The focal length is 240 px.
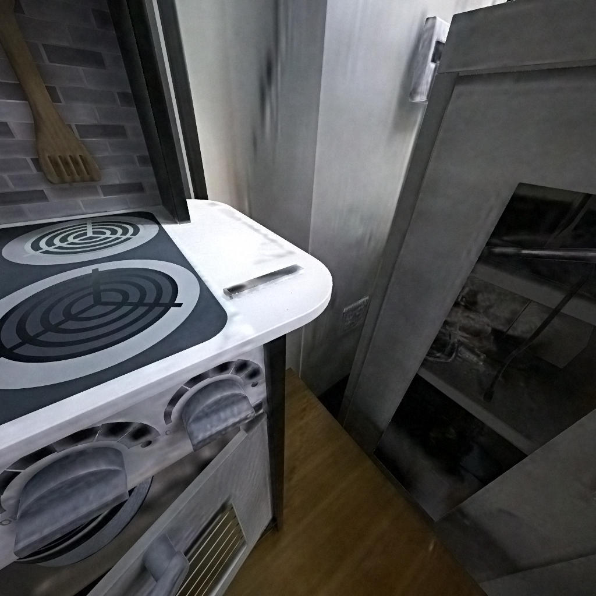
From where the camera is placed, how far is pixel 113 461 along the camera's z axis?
123 mm

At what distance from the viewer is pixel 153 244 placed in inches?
8.66

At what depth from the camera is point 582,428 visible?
316mm

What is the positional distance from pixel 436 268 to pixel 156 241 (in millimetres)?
396

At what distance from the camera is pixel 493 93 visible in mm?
280

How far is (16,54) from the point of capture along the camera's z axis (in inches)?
7.83

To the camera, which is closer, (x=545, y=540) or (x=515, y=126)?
(x=515, y=126)

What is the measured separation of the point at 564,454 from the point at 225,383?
0.49 metres

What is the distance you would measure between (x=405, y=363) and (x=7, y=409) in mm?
546

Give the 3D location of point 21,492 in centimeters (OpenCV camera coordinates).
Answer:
(-12.7, 8.9, 11.1)

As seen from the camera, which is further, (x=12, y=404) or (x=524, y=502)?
(x=524, y=502)

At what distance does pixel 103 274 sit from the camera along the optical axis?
0.575 feet

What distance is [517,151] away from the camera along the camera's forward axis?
280 mm

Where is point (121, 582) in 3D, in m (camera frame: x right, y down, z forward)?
(-0.102, 0.165, 0.140)

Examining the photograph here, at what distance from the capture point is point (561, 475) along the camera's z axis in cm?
35.2

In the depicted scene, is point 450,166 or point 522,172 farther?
point 450,166

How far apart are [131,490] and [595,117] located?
582 mm
